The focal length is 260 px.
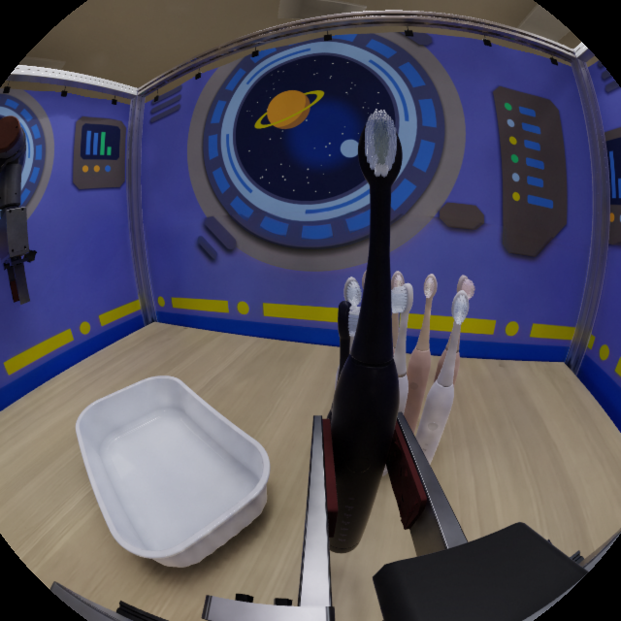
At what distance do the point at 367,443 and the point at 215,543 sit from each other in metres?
0.19

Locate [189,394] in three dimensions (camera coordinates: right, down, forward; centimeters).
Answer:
(-14.9, 10.3, 29.0)

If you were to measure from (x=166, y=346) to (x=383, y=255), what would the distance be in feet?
1.99

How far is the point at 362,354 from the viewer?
0.08 meters

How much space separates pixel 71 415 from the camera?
0.29m

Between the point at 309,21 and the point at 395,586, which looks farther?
the point at 309,21

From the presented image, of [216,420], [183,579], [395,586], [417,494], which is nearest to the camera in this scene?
[395,586]

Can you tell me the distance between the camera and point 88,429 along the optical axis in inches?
8.76

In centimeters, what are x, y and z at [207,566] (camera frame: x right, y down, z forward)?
(-9.0, 22.3, 13.9)

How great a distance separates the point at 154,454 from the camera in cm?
25.2

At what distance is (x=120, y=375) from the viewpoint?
42.2cm

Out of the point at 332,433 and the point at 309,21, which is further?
the point at 309,21

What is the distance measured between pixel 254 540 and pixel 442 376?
22.2 cm

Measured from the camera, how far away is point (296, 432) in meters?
0.32

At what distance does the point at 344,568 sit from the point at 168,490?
0.634 ft

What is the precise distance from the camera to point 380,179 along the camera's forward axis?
6.4 centimetres

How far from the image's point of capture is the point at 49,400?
310 mm
